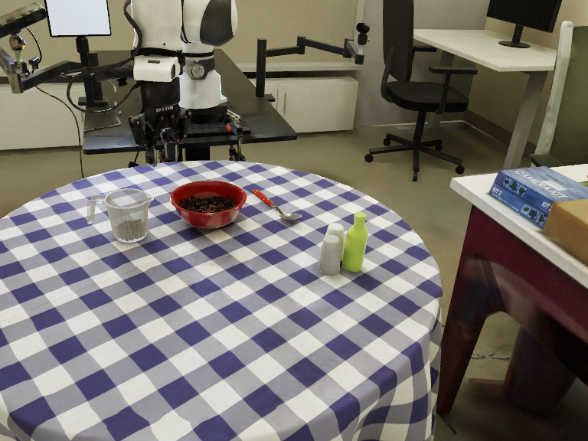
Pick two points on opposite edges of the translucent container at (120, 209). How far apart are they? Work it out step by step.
Real span ≈ 10.6 cm
Opposite edges: (120, 189), (120, 241)
Span in the image = 241 - 189 = 52 px
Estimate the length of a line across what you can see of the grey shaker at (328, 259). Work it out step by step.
Real span ≈ 7.8 cm
Opposite edges: (328, 275), (330, 235)
Span in the image = √((330 - 328)² + (275 - 235)²) = 40 px
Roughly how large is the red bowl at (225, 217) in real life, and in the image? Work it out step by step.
Real span ≈ 14.5 cm
Opposite edges: (172, 204), (242, 204)
Span in the image = 242 - 172 = 70 px
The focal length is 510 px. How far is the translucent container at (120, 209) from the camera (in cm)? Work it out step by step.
Distance = focal length · real span / span in the image = 510 · 10.6 / 52 = 104.0 cm
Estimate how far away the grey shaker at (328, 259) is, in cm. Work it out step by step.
Distance = focal length · real span / span in the image = 510 · 7.8 / 40 = 99.5 cm
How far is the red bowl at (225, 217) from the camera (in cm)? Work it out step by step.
Distance = focal length · real span / span in the image = 510 · 14.5 / 70 = 105.6 cm
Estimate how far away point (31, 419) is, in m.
0.657
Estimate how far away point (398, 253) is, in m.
1.057
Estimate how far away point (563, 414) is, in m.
1.665
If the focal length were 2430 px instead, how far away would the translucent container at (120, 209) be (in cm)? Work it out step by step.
Distance = focal length · real span / span in the image = 2430 · 10.6 / 52 = 495.3 cm
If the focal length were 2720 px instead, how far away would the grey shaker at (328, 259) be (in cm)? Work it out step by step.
Distance = focal length · real span / span in the image = 2720 · 7.8 / 40 = 530.4 cm
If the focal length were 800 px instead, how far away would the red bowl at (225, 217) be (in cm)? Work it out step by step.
Distance = focal length · real span / span in the image = 800 · 14.5 / 70 = 165.7 cm
